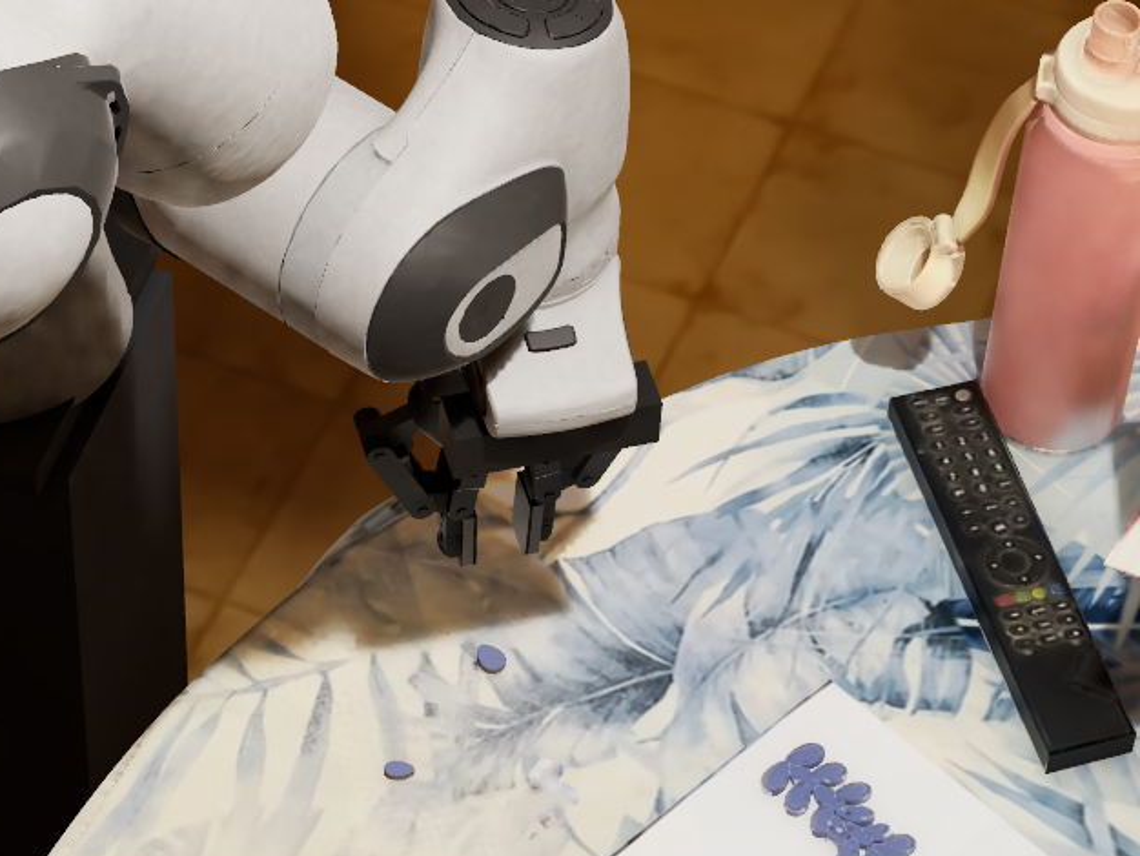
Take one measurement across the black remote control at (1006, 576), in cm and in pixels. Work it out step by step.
Actual span ≈ 4.6 cm
Opposite edges: (965, 595), (1056, 554)
Apparent span = sqrt((1056 - 965)^2 + (595 - 554)^2) = 100 px
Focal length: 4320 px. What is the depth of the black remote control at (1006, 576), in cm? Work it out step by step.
Distance = focal length * actual span / apparent span = 4320 * 4.6 / 100 = 198.7 cm
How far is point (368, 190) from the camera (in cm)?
168.9
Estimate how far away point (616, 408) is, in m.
1.792
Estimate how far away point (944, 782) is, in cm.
194.1
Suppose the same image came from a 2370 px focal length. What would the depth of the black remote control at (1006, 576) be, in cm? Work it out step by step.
Distance = focal length * actual span / apparent span = 2370 * 4.6 / 100 = 109.0 cm
